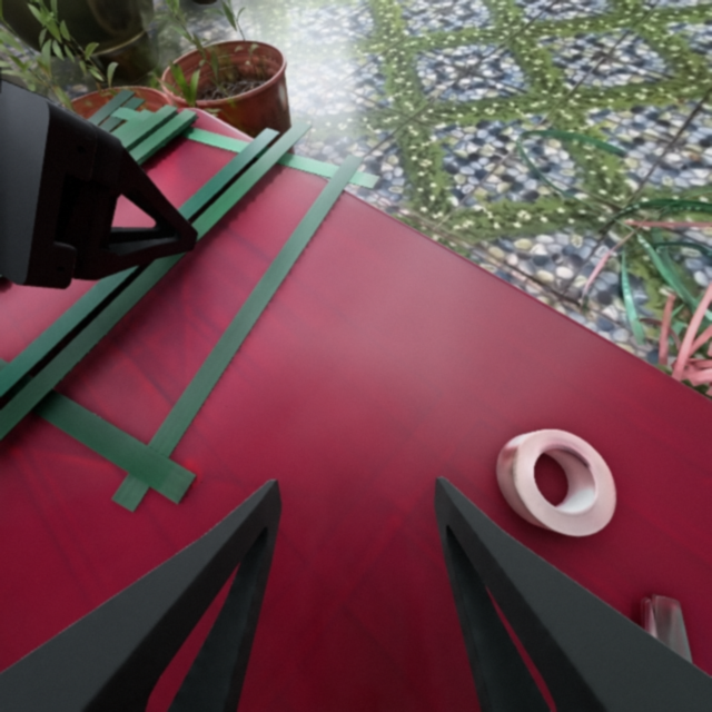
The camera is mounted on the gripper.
What is the distance between the camera and the red round plant pot near column 152, row 101?
78 centimeters
The tape roll near column 514, row 464 or the green strip near column 117, row 310: which one is nearer the camera?
the tape roll
Q: distance between the green strip near column 117, row 310 and the tape roll near column 514, row 464?
25 centimeters
